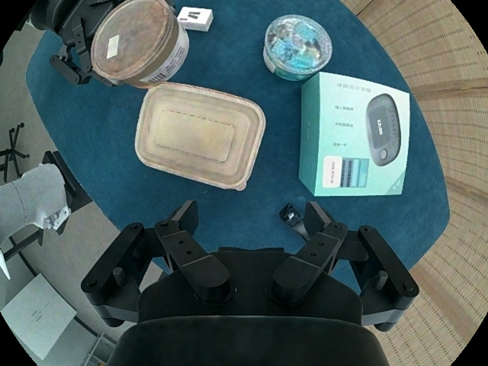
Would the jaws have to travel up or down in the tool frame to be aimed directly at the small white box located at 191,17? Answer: up
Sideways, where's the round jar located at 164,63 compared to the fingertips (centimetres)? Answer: left by 7.7
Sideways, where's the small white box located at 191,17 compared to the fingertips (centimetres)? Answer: left by 10.1
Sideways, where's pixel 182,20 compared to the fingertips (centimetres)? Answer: left by 11.7
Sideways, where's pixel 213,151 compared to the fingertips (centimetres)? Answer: left by 5.1
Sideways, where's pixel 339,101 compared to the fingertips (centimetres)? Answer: right by 11.1
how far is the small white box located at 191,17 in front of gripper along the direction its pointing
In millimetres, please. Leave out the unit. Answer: 157
